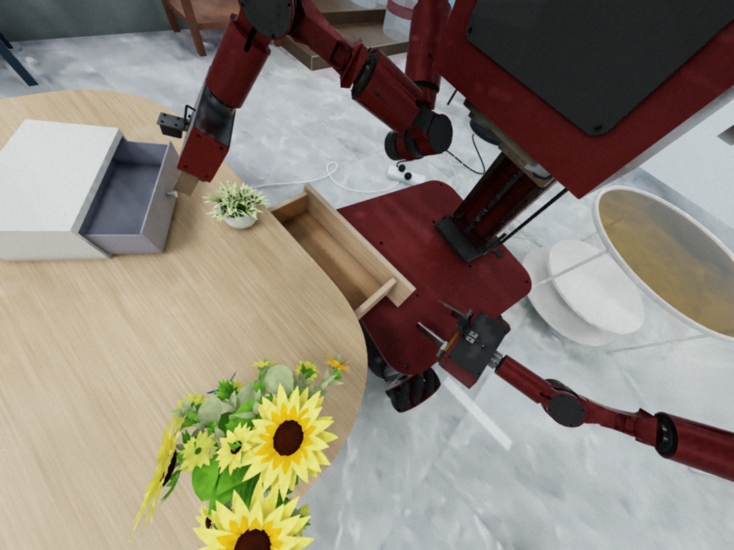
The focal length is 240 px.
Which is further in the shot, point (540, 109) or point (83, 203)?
point (83, 203)

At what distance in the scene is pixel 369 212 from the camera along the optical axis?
2.564 ft

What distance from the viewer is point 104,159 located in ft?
1.37

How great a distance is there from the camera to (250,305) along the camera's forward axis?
43.4 centimetres

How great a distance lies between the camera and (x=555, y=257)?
41.95 inches

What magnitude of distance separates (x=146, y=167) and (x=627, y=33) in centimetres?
77.4

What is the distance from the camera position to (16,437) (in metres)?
0.30

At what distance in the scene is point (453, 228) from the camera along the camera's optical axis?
0.81 metres

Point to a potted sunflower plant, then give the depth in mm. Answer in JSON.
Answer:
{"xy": [257, 469], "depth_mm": 225}

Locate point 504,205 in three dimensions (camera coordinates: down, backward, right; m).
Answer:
(-0.195, -0.657, 0.384)

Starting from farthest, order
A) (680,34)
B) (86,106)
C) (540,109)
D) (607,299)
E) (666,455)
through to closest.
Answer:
(607,299) > (86,106) > (666,455) > (540,109) > (680,34)

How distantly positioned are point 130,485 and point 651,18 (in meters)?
0.74

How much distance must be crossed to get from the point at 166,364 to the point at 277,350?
0.16 meters

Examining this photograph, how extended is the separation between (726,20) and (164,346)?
2.272 feet

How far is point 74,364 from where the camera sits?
34.3 cm

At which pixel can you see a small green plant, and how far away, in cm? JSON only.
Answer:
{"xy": [238, 216], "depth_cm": 46.6}

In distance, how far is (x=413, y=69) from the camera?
17.43 inches

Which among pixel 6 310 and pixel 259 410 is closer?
pixel 259 410

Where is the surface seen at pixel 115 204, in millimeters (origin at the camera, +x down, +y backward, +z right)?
(-138, -459, -490)
